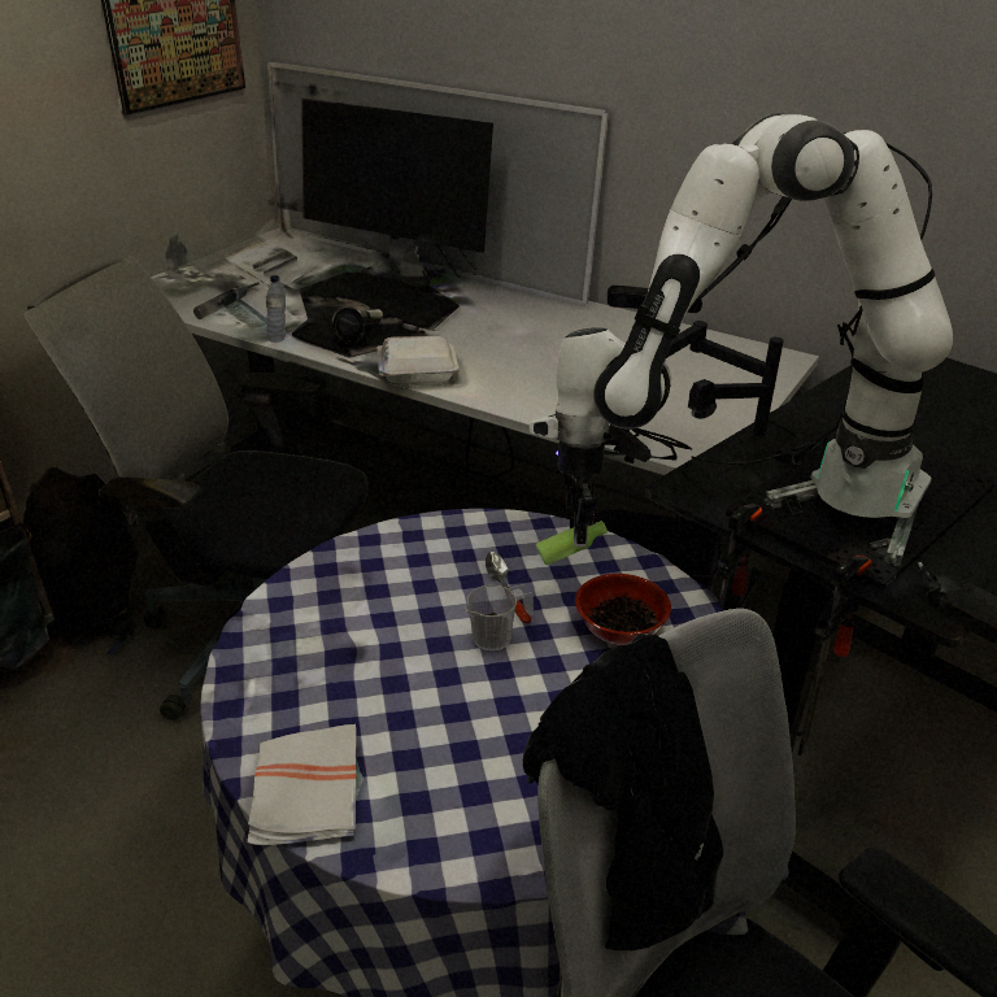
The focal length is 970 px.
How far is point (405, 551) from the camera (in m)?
1.887
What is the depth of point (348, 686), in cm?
157.6
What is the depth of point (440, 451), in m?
3.559
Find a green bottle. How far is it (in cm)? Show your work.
Pixel: (564, 543)
Edges: (540, 554), (606, 526)
Span in the image = √((606 − 540)² + (554 − 526)²) = 72 px
True span ≈ 12.1 cm
Depth = focal length × true span ÷ span in the image = 970 × 12.1 ÷ 72 = 163.0 cm
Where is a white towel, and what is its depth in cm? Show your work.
Pixel: (316, 808)
Edges: (253, 792), (363, 778)
Span in the image = √((363 − 253)² + (792 − 778)²) = 111 px
True span ≈ 15.8 cm
Depth = focal length × true span ÷ span in the image = 970 × 15.8 ÷ 111 = 138.1 cm
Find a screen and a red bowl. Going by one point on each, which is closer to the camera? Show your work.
Screen: pixel (395, 160), depth ≈ 286.0 cm
Red bowl: pixel (632, 584), depth ≈ 173.9 cm
Depths: 173.9 < 286.0
Closer to the camera: red bowl
